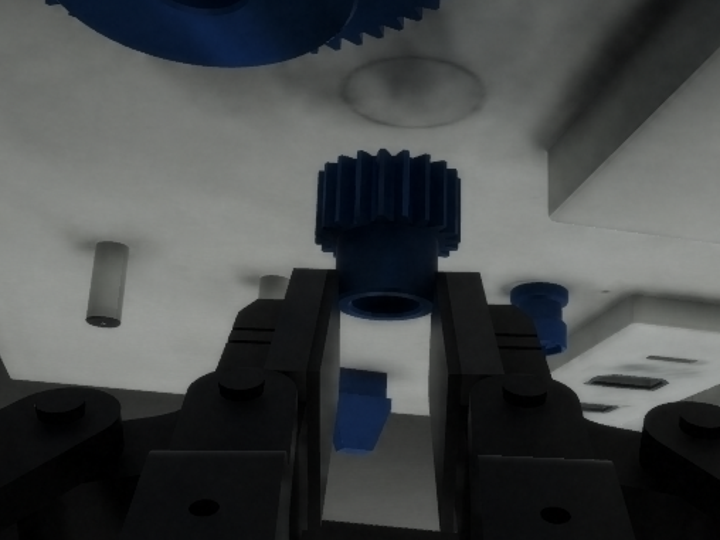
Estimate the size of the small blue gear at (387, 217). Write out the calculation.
Real size ≈ 2.6 cm
Opposite edges: (387, 150), (387, 320)
Size in pixels = 320 - 150 = 170 px
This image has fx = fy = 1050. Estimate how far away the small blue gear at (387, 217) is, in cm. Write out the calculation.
Distance = focal length * real size / size in pixels = 1050 * 2.6 / 170 = 16.1 cm
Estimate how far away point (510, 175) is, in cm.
19.6
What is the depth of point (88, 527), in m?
0.108
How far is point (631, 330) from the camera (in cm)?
25.9
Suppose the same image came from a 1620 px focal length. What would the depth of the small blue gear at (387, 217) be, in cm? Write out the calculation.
Distance = focal length * real size / size in pixels = 1620 * 2.6 / 170 = 24.8 cm
